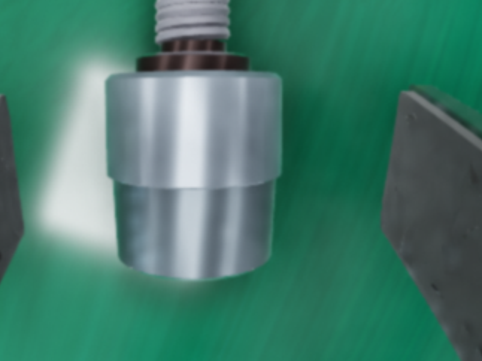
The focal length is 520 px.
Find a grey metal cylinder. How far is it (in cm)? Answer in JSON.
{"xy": [166, 123], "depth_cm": 8.0}
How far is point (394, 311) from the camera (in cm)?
11.8
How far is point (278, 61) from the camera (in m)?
0.110
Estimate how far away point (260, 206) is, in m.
0.087
